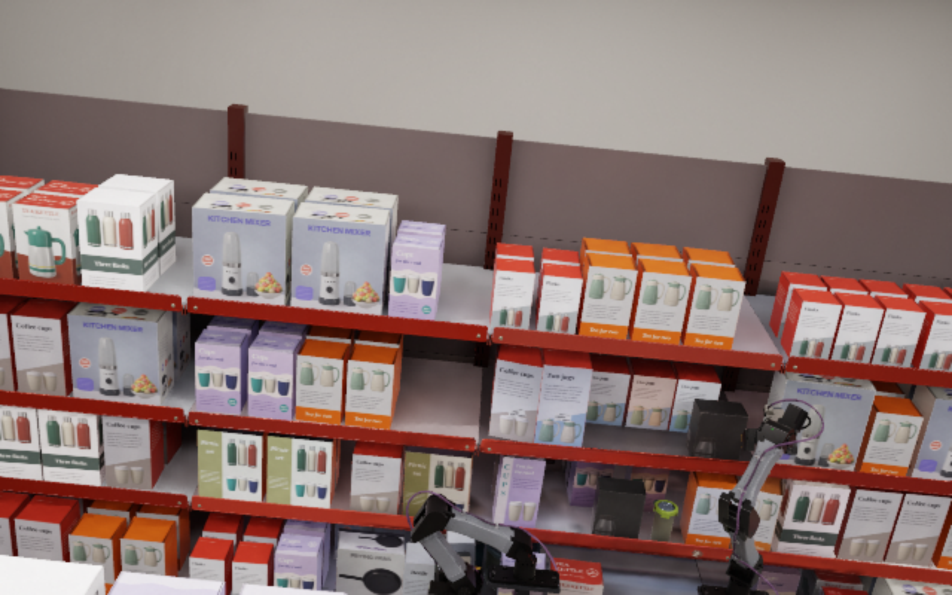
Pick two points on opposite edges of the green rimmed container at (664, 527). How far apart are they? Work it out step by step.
Actual span ~ 12.9 cm
Edges: (662, 541), (666, 499)
Apparent span = sqrt((666 - 662)**2 + (541 - 499)**2) = 42 px
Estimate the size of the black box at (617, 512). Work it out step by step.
Actual span ~ 18.4 cm
Edges: (615, 536), (621, 479)
Apparent span = sqrt((621 - 615)**2 + (536 - 479)**2) = 57 px
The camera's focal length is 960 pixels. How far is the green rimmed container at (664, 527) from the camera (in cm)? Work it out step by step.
Depth = focal length * actual span / apparent span = 960 * 12.9 / 42 = 294.9 cm
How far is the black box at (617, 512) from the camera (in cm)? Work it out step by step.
Depth = focal length * actual span / apparent span = 960 * 18.4 / 57 = 309.9 cm
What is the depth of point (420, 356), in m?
3.36
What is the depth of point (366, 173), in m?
3.12
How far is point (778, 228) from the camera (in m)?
3.14
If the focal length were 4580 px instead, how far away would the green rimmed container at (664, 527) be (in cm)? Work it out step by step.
Depth = focal length * actual span / apparent span = 4580 * 12.9 / 42 = 1406.7 cm
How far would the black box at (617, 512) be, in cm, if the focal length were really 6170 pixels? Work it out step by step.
Depth = focal length * actual span / apparent span = 6170 * 18.4 / 57 = 1991.7 cm
